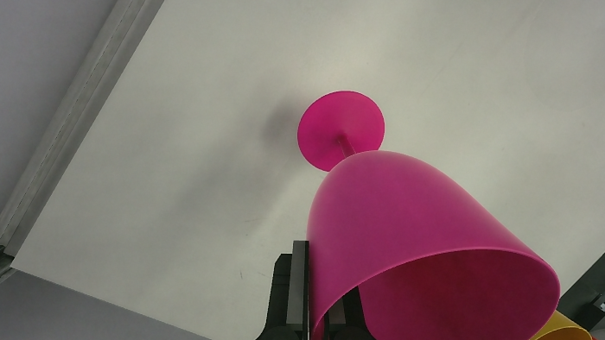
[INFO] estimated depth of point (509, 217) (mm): 380
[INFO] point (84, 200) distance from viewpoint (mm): 279
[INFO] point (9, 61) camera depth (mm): 205
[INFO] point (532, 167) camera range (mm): 361
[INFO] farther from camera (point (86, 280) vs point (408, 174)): point (86, 280)
